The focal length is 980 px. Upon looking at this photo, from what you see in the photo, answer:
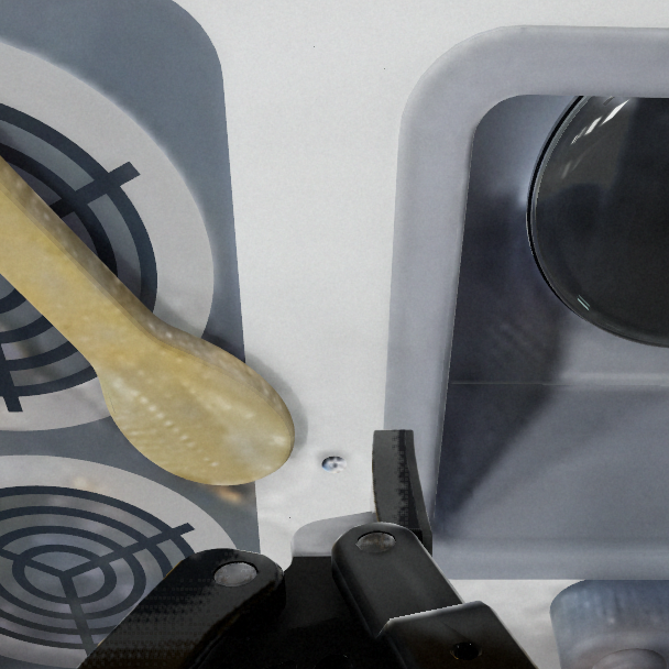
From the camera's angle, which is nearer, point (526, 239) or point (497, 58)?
point (497, 58)

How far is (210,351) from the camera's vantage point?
0.812 ft

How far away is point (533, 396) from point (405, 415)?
0.333 feet

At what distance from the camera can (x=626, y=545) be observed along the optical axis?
1.014 ft

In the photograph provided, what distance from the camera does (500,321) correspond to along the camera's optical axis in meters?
0.339

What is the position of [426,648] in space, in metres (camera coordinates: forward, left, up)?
(0.093, -0.009, -0.030)

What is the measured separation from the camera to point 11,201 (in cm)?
21.3

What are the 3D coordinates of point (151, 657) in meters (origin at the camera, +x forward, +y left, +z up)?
(0.101, 0.019, -0.033)

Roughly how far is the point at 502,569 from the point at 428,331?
10.7 cm

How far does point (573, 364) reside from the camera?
1.156 feet

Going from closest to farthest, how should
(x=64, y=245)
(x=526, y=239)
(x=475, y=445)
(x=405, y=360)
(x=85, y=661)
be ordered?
(x=85, y=661) → (x=64, y=245) → (x=405, y=360) → (x=526, y=239) → (x=475, y=445)

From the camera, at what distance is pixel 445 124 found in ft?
0.683

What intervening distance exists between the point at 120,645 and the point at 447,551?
216 mm

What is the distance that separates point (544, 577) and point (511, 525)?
21 millimetres

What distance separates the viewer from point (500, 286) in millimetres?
329

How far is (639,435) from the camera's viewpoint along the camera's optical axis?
0.341 metres
